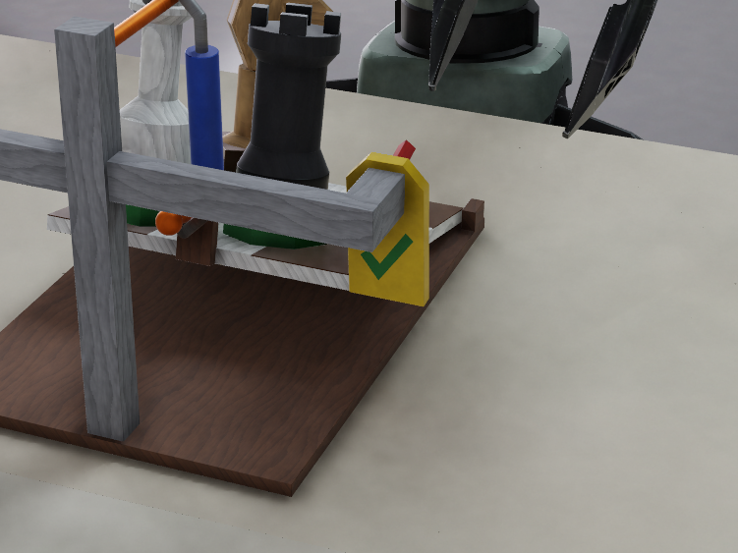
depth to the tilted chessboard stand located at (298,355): 759 mm.
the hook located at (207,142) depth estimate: 704 mm.
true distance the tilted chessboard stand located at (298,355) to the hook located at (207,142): 107 mm.
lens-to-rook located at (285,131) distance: 755 mm.
